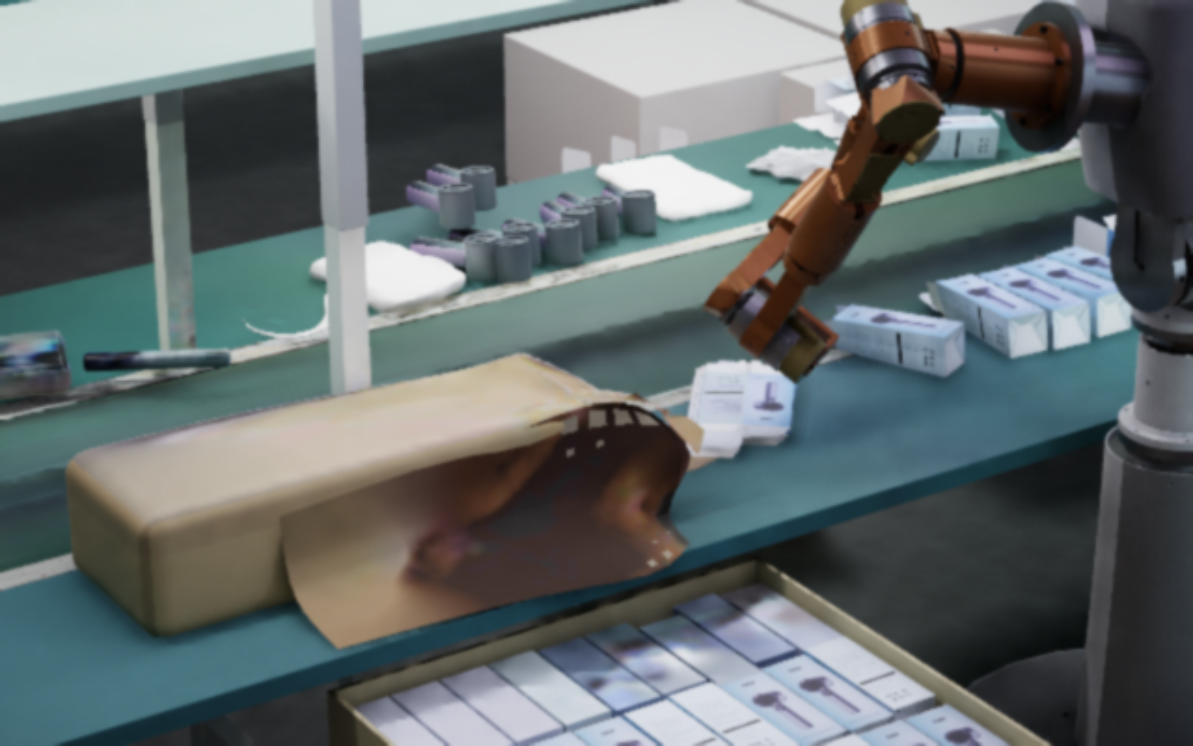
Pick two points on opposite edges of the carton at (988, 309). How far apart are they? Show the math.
Actual size ≈ 7.3 cm
Endpoints: (976, 335), (1000, 287)
Size in pixels = sqrt((1000 - 976)^2 + (335 - 287)^2) = 54 px
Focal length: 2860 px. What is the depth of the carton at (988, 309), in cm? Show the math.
Depth = focal length * actual size / size in pixels = 2860 * 7.3 / 54 = 386.6 cm
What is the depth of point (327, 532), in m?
3.088
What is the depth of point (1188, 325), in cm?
332.0
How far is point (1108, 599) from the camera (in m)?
3.486
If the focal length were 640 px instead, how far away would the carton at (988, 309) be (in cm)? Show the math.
Depth = focal length * actual size / size in pixels = 640 * 7.3 / 54 = 86.5 cm
